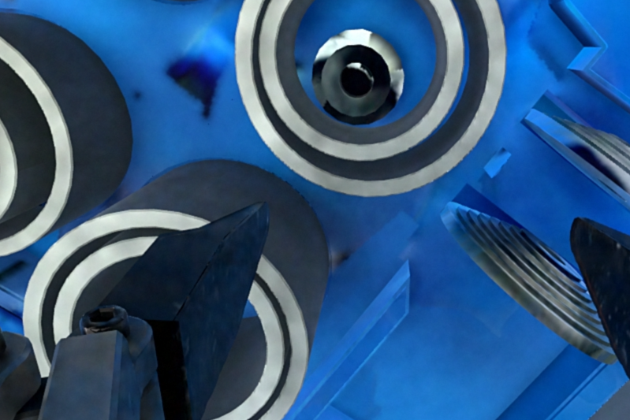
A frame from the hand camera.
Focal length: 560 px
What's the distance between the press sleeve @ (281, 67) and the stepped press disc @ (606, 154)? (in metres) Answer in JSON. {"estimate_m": 0.109}
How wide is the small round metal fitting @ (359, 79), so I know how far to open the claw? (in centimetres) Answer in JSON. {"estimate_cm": 3.4}
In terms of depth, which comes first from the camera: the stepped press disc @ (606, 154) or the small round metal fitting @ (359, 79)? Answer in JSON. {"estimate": "stepped press disc"}
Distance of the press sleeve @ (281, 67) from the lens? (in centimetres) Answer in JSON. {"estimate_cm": 18.5}
